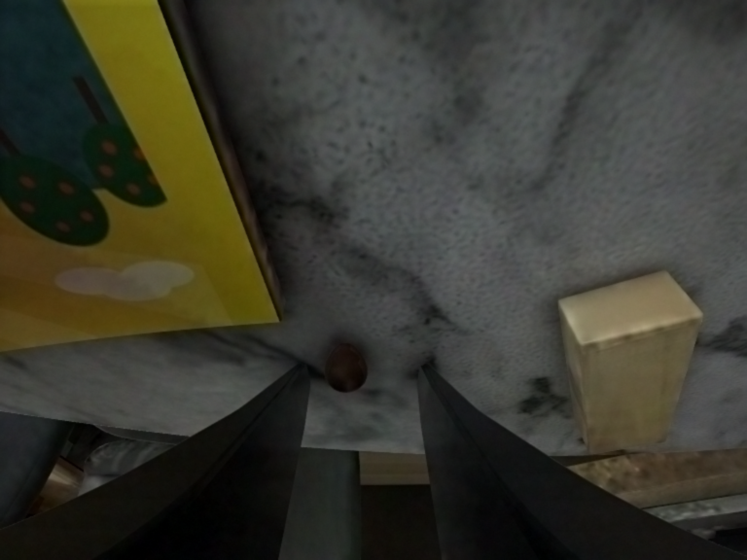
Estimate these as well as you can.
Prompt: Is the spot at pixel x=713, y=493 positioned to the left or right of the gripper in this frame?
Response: right

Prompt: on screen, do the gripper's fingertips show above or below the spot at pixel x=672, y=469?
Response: above

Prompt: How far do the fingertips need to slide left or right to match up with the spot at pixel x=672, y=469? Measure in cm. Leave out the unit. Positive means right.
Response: +25.9

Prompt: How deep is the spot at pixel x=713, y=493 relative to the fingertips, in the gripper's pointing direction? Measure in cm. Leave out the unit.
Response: 4.2

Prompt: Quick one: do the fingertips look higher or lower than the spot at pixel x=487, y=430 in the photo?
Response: higher

